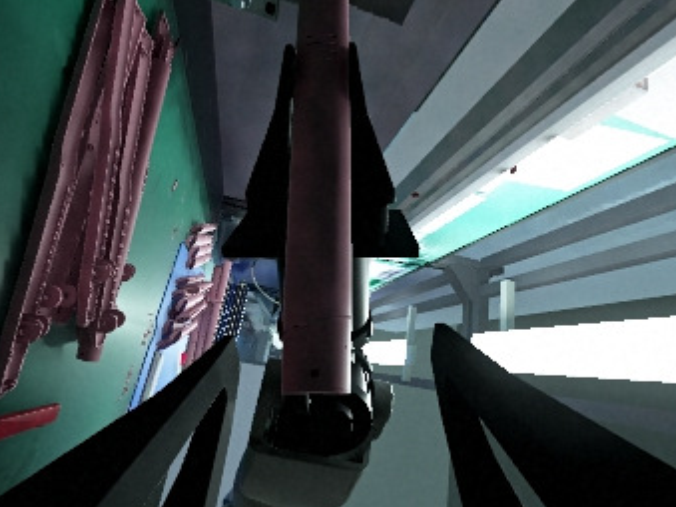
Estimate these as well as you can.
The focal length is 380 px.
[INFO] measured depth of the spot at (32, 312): 27 centimeters.
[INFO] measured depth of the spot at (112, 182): 31 centimeters.
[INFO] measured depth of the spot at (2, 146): 22 centimeters.
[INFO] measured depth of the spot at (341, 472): 29 centimeters.
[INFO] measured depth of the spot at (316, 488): 30 centimeters.
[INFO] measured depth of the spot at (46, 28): 22 centimeters.
